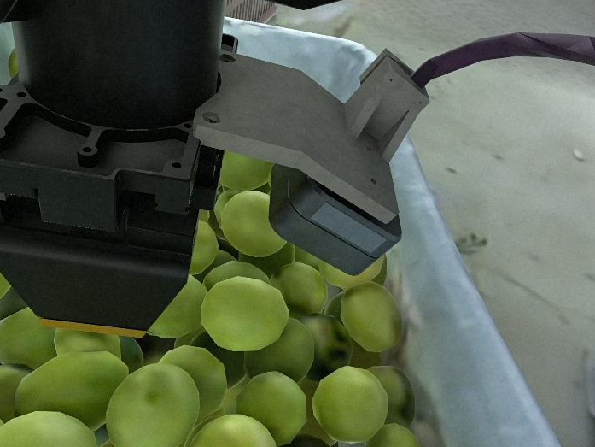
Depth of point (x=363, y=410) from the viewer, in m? around 0.237 m
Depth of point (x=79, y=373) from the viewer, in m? around 0.214 m
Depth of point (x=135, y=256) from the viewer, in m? around 0.165 m
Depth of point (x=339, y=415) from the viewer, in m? around 0.237 m
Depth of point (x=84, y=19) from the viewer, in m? around 0.131 m
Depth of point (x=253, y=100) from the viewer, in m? around 0.170 m
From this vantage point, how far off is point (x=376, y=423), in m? around 0.241 m
